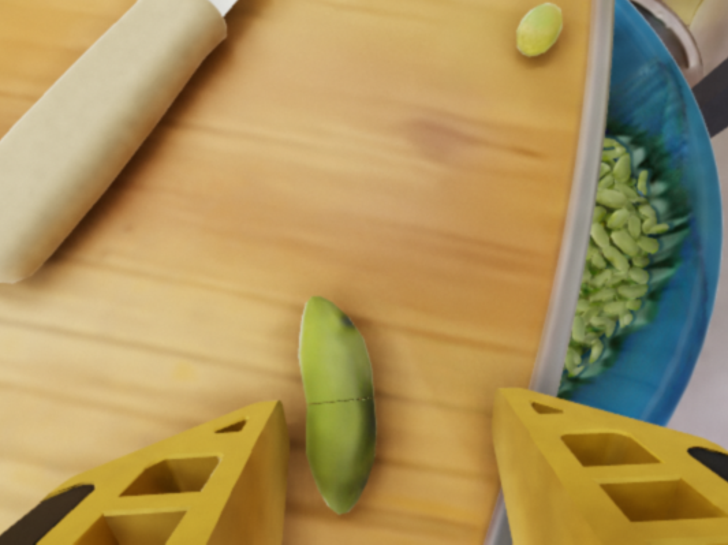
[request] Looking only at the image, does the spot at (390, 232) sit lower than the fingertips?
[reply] no
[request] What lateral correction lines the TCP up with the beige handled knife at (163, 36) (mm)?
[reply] left 51 millimeters
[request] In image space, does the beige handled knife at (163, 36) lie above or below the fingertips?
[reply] above
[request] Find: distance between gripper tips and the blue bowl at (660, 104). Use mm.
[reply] approximately 281 millimeters
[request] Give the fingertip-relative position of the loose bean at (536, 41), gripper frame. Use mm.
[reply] right 39 millimeters, then up 68 millimeters, then forward 58 millimeters
